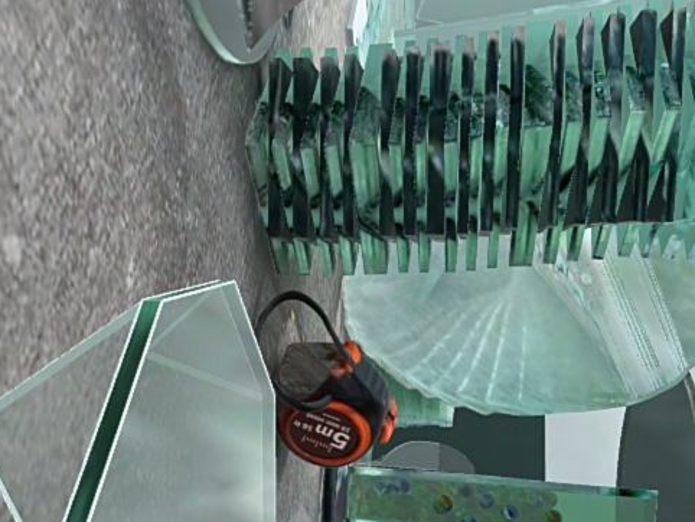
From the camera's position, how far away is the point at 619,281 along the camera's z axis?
517 millimetres

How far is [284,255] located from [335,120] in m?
0.085

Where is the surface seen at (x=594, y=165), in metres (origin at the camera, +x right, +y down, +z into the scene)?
(0.110, -0.042, 0.354)

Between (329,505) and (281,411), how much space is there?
20.1 centimetres

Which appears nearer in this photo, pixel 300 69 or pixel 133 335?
pixel 133 335

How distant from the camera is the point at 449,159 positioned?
0.355 metres

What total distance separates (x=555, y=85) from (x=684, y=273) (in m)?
0.241

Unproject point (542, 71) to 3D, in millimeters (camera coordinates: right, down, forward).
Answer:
(89, -87, 367)

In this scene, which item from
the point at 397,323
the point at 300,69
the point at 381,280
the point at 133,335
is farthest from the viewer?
the point at 381,280

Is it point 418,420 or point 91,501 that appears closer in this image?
point 91,501

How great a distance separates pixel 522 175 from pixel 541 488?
0.344 m

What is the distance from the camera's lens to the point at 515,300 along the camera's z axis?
57.2cm

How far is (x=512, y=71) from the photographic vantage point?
35.8cm

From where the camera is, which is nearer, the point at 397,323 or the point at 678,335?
the point at 678,335

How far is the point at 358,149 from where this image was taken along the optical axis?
355mm

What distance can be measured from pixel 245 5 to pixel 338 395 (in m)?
0.196

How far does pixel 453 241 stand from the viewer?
395mm

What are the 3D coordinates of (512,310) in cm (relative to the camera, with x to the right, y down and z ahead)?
(12.2, 3.9, 56.7)

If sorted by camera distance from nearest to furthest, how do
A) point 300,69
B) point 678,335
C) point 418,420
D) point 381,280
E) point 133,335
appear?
1. point 133,335
2. point 300,69
3. point 678,335
4. point 381,280
5. point 418,420

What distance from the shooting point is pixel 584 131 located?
1.155ft

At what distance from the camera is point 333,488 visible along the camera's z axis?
22.52 inches

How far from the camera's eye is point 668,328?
0.507 m

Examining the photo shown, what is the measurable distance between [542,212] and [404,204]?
2.69 inches
